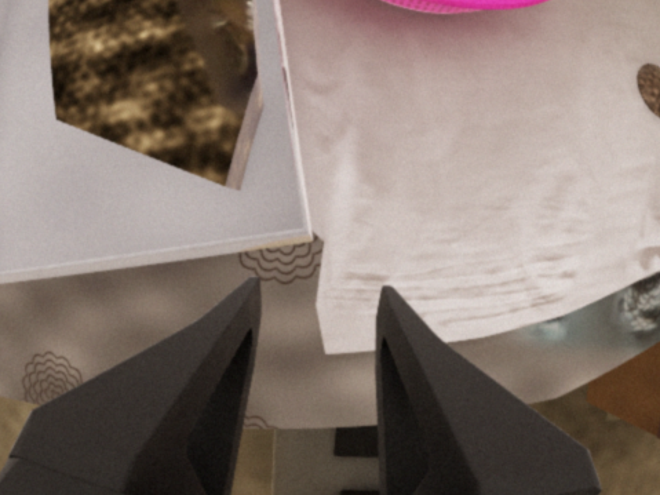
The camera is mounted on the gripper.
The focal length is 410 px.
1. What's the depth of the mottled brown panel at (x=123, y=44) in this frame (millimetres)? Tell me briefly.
It's about 249 millimetres away.
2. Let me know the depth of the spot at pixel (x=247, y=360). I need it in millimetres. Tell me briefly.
I'd estimate 102 millimetres.
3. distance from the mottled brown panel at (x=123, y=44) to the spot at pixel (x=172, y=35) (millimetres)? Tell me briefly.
About 41 millimetres.
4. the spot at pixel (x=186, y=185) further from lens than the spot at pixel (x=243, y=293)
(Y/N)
Y
